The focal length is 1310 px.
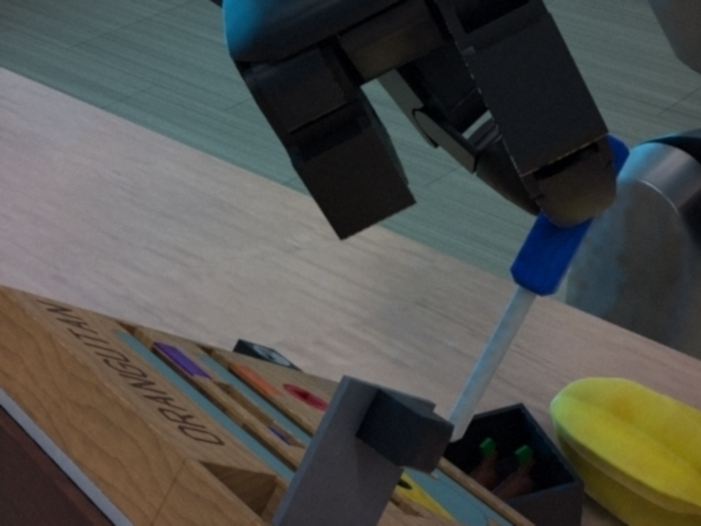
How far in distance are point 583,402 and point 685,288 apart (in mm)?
279

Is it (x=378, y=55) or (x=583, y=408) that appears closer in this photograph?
(x=378, y=55)

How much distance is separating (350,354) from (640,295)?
0.796ft

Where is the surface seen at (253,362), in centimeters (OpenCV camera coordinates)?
(-3.8, 3.9, 51.4)

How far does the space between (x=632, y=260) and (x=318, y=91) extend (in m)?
0.52

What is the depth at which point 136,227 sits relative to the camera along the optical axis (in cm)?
81.3

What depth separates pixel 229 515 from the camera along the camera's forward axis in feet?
1.11

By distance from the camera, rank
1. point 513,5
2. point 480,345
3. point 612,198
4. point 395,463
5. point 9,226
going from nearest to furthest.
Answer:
point 395,463
point 513,5
point 612,198
point 480,345
point 9,226

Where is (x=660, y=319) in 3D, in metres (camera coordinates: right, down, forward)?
(0.199, 0.036, 0.844)

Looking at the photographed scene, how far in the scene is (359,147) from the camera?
14.80 inches

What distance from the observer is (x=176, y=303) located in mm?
739

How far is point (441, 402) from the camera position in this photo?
25.82 inches

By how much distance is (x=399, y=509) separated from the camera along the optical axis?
41.3cm

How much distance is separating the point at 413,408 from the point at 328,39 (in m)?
0.11

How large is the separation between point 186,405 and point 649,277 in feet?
1.63

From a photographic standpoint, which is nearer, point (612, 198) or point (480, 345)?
point (612, 198)

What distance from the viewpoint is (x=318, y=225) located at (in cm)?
81.0

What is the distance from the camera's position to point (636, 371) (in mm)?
673

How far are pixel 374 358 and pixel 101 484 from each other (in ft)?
1.07

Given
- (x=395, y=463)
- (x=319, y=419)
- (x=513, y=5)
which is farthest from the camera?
(x=319, y=419)

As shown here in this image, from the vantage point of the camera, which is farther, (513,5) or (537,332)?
(537,332)

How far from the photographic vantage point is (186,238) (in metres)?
0.80

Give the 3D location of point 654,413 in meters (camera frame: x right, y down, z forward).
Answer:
(0.130, 0.064, 0.559)
